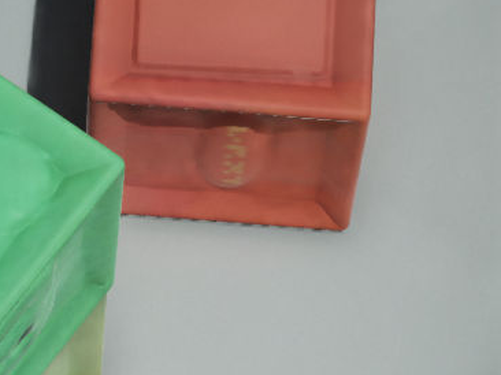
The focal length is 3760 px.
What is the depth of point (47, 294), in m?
0.661
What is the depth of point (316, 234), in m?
0.758
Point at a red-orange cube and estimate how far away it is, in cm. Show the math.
Pixel: (279, 52)
Endpoints: (93, 31), (373, 52)
Apparent size = √((373 - 93)² + (52 - 31)²) = 281 px
Actual size ≈ 5.3 cm
Distance from the camera = focal length · actual size / apparent size = 3760 · 5.3 / 281 = 70.9 cm
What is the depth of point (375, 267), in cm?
75.5
